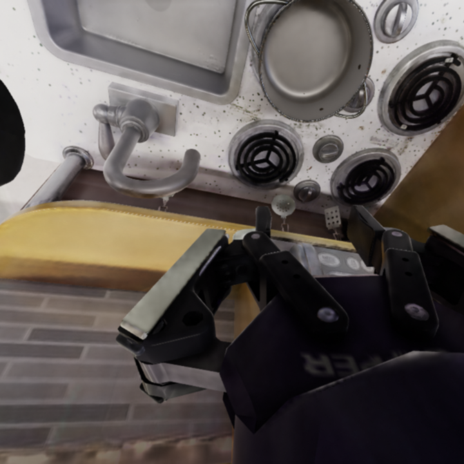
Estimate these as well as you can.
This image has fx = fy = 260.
Q: left/right + up/down from the tool axis to the tap lever
Tell me briefly.
A: 9.3 in left and 1.7 in up, then it's aligned.
Q: Which way should the end effector shift to line up with the tap spout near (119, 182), left or right? Tell me briefly.
A: left
Q: Work out whether, in its camera frame, the gripper shifts up or down to point straight at the hob knob near (404, 12). Tell me briefly.
A: The answer is up.
Q: The silver pot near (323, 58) sideways from the fingers: how far? Tell me briefly.
A: Around 2.2 in right.
Q: Which direction, up or down in its own view, must the hand go to point right at the silver pot? Tell me briefly.
A: Move up in the image.
Q: Before approaching point (118, 142), how far must I move horizontally and vertically to be lined up? Reply in plain English.
A: Needs 7.9 in left and 0.6 in up to point at point (118, 142).
Q: What's the left-right separation from the fingertips to the hob knob near (404, 12)? Tell me briefly.
A: About 5.8 in right.
Q: Point (107, 332): how do the jaws need to move on all three axes to get there? Tell me briefly.
A: 7.7 in left, 6.1 in down and 1.8 in forward.
